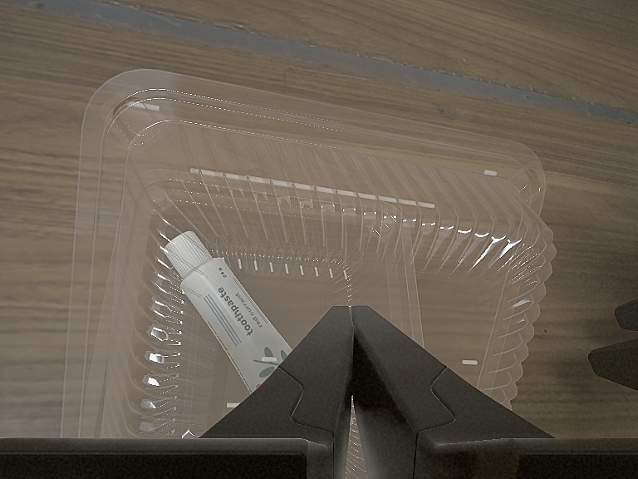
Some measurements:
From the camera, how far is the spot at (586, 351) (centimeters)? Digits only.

29.6

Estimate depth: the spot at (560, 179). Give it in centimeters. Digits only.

35.9

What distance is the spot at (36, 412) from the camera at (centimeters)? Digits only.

19.7

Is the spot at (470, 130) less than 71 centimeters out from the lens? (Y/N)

Y

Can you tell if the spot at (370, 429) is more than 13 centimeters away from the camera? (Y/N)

N

